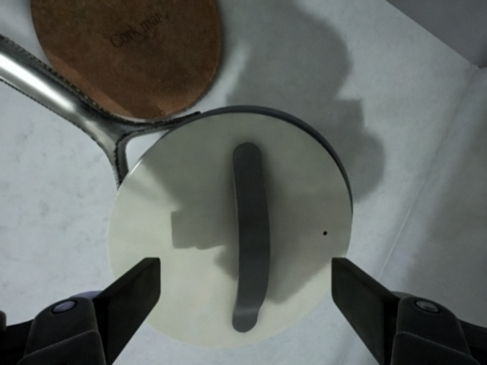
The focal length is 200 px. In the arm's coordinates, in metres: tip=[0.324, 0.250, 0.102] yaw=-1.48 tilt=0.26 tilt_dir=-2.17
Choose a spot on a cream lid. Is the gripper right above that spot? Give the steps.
Cream lid: at (209, 229)
Where the gripper would land: (240, 250)
Gap right in the image ~ -0.018 m
Gap up in the image ~ 0.003 m
Image right, in the arm's axes = (cos(yaw), sin(yaw)) = (cos(-1.48), sin(-1.48)) = (0.091, -0.996)
Image up, in the arm's axes = (-sin(yaw), cos(yaw)) = (0.996, 0.091)
Move = gap right * image right + gap up * image up = -0.018 * (0.091, -0.996) + 0.003 * (0.996, 0.091) = (0.001, 0.018) m
New position = tip + move = (0.324, 0.250) + (0.001, 0.018) = (0.325, 0.268) m
Length of the move = sqrt(0.001**2 + 0.018**2) = 0.018 m
Lined up (within 0.02 m)? 0.018 < 0.02, so yes
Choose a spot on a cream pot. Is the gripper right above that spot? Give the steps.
Cream pot: at (47, 87)
Where the gripper would land: (240, 250)
Gap right in the image ~ -0.114 m
Gap up in the image ~ 0.102 m
Image right, in the arm's axes = (cos(yaw), sin(yaw)) = (cos(-1.48), sin(-1.48)) = (0.091, -0.996)
Image up, in the arm's axes = (-sin(yaw), cos(yaw)) = (0.996, 0.091)
Move = gap right * image right + gap up * image up = -0.114 * (0.091, -0.996) + 0.102 * (0.996, 0.091) = (0.091, 0.123) m
New position = tip + move = (0.324, 0.250) + (0.091, 0.123) = (0.415, 0.373) m
Length of the move = sqrt(0.091**2 + 0.123**2) = 0.153 m
Lined up (within 0.02 m)? 0.153 >= 0.02, so no
